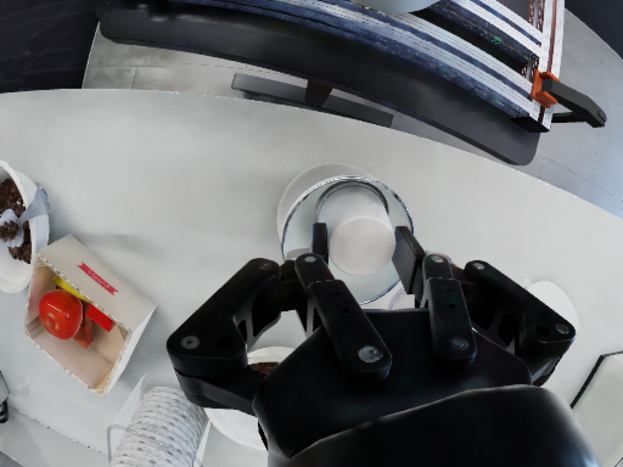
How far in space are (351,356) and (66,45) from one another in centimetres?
162.7

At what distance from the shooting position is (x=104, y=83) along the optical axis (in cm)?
94.9

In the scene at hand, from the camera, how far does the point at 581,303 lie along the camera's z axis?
0.338 metres

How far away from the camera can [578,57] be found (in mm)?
1001

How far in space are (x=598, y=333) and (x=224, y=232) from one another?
0.641 m

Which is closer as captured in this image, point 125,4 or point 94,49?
point 125,4

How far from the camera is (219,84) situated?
99.9 cm

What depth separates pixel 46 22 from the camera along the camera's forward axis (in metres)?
0.818

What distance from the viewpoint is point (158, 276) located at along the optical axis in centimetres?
28.6

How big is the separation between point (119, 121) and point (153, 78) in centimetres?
97.1

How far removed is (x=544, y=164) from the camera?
1145mm

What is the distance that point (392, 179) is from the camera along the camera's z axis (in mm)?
275

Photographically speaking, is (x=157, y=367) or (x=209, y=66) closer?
(x=157, y=367)

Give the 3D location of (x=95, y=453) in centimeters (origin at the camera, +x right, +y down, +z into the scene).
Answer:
(-39.8, 40.5, 36.0)

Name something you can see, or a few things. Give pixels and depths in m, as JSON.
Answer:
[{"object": "silver spoon", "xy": [40, 208], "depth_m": 0.182}, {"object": "red toy tomato", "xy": [68, 321], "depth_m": 0.237}, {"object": "light box", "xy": [128, 330], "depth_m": 0.235}]

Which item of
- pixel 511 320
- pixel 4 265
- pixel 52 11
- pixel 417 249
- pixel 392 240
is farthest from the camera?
pixel 52 11

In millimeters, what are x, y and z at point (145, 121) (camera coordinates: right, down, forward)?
(-157, -106, 246)

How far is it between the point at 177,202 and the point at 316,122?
14.9cm
